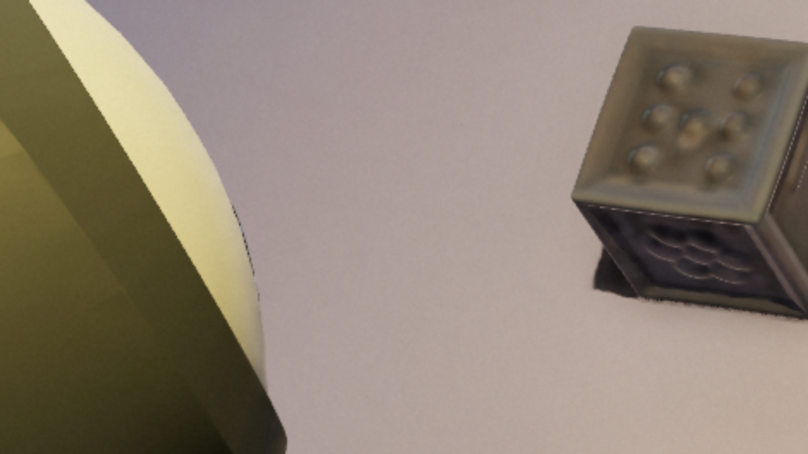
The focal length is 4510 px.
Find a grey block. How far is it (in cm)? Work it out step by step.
Location: (748, 219)
Edge pixels: (706, 305), (742, 36)
Size in the image = sqrt((742 - 706)^2 + (305 - 36)^2) = 271 px
Actual size: about 7.5 cm
Depth = focal length * actual size / size in the image = 4510 * 7.5 / 271 = 124.8 cm
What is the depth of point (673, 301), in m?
1.212
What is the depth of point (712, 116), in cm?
117.0
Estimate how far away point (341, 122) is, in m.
1.285
